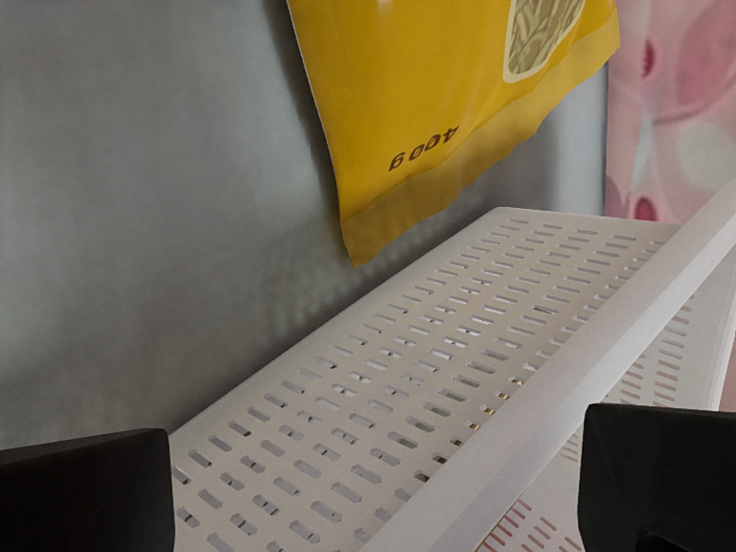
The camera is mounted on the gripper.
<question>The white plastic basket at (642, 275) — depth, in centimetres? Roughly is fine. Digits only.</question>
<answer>19</answer>
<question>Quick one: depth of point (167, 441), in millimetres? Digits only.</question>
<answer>69</answer>
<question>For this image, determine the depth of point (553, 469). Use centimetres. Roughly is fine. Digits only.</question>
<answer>40</answer>
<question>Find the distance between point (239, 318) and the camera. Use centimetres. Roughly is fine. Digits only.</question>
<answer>22</answer>
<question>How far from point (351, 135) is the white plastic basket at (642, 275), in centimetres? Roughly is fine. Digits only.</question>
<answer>10</answer>
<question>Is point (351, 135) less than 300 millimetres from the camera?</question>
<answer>yes</answer>
